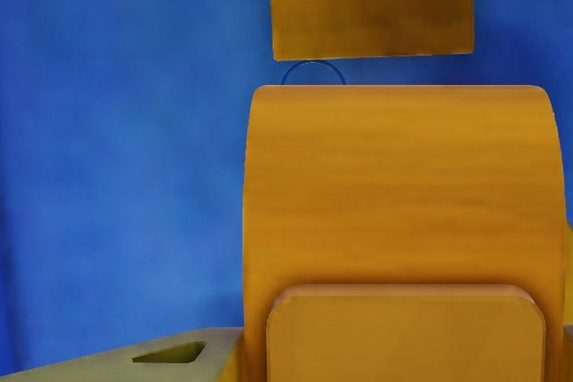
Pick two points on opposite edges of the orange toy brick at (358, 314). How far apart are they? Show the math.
Real size ≈ 3.2 cm
Edge pixels: (244, 314), (563, 314)
Apparent size = 563 - 244 = 319 px
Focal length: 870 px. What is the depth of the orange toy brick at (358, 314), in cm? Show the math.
Depth = focal length × real size / apparent size = 870 × 3.2 / 319 = 8.7 cm
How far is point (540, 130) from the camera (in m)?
0.089
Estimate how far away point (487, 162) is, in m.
0.087
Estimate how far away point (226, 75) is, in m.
0.162
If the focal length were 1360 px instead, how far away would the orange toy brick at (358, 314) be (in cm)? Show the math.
Depth = focal length × real size / apparent size = 1360 × 3.2 / 319 = 13.6 cm
